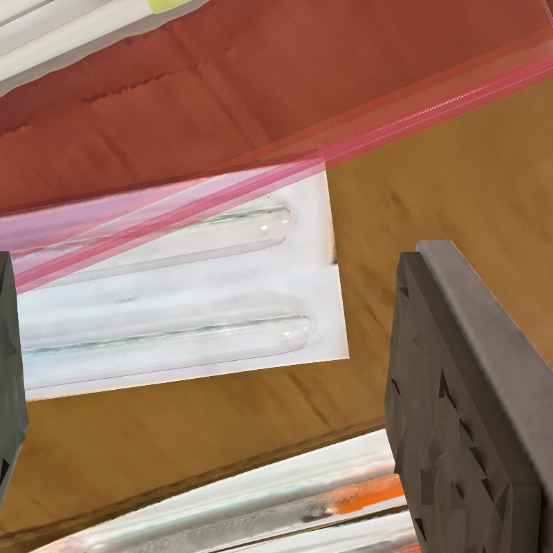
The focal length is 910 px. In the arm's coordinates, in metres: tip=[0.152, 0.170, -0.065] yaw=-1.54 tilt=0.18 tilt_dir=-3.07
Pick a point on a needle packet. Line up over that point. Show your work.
Needle packet: pixel (43, 41)
Where the gripper would land: (206, 218)
Offset right in the picture ≈ -0.029 m
Offset up in the picture ≈ 0.009 m
Picture right, in the arm's axes = (cos(yaw), sin(yaw)) = (cos(-1.54), sin(-1.54)) = (0.031, -1.000)
Picture up, in the arm's axes = (-sin(yaw), cos(yaw)) = (1.000, 0.031)
Move = offset right * picture right + offset up * picture up = -0.029 * (0.031, -1.000) + 0.009 * (1.000, 0.031) = (0.008, 0.029) m
New position = tip + move = (0.152, 0.170) + (0.008, 0.029) = (0.160, 0.199) m
Length of the move = sqrt(0.008^2 + 0.029^2) = 0.030 m
Lined up already (within 0.02 m)? 0.030 >= 0.02, so no
